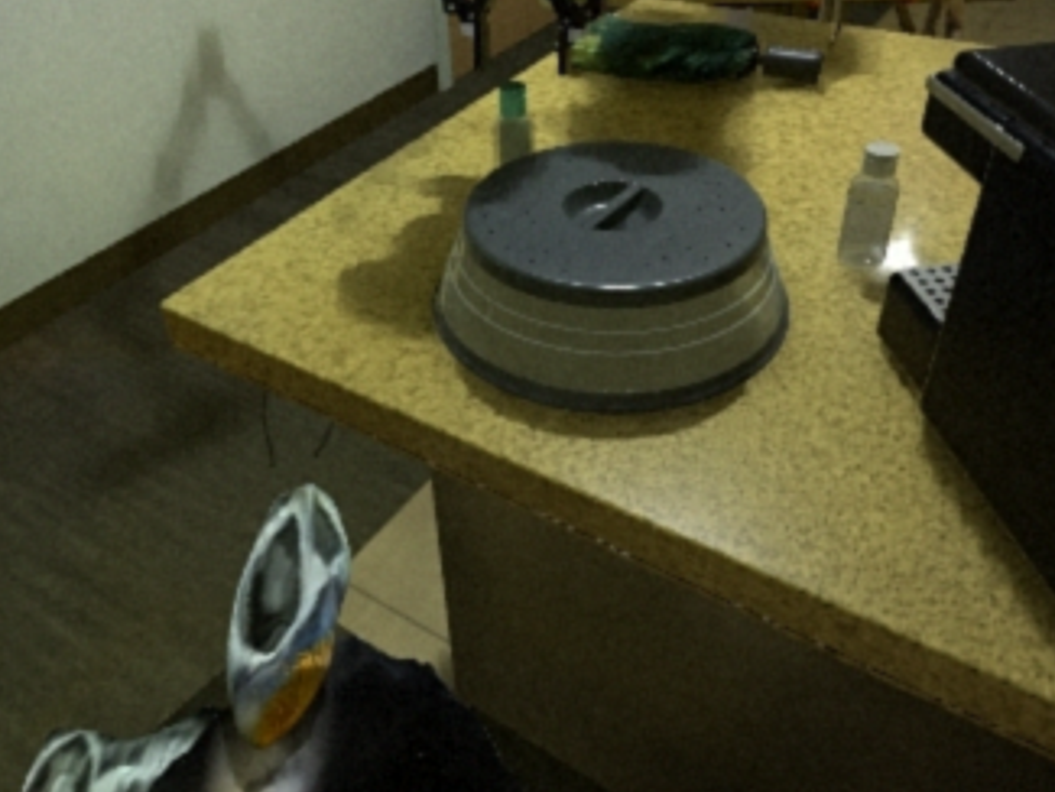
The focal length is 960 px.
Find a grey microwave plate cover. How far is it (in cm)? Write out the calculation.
Pixel: (582, 271)
Edges: (442, 277), (779, 277)
Apparent size = 779 - 442 = 337 px
Physical size ≈ 23.4 cm
Depth = focal length · physical size / apparent size = 960 · 23.4 / 337 = 66.7 cm
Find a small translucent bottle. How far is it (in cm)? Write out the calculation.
Pixel: (865, 228)
Edges: (858, 269), (876, 179)
Apparent size = √((876 - 858)² + (269 - 179)²) = 92 px
Physical size ≈ 7.2 cm
Depth = focal length · physical size / apparent size = 960 · 7.2 / 92 = 75.1 cm
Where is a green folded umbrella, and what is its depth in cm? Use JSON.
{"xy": [637, 53], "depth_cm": 104.1}
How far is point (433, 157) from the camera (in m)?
0.942
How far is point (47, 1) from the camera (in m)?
2.034
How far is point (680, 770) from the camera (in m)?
1.161
